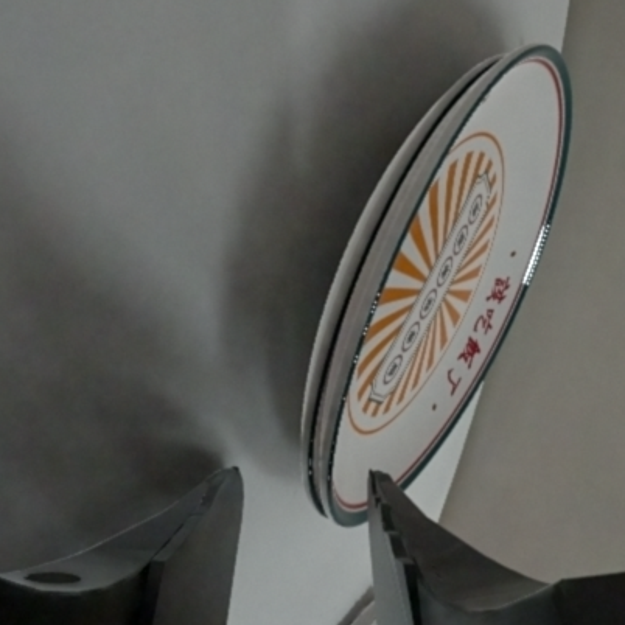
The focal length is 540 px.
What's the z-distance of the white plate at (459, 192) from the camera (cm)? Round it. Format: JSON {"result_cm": 16}
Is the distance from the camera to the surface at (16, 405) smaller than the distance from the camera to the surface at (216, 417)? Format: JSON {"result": true}
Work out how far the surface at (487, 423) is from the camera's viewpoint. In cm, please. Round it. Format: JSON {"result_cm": 49}
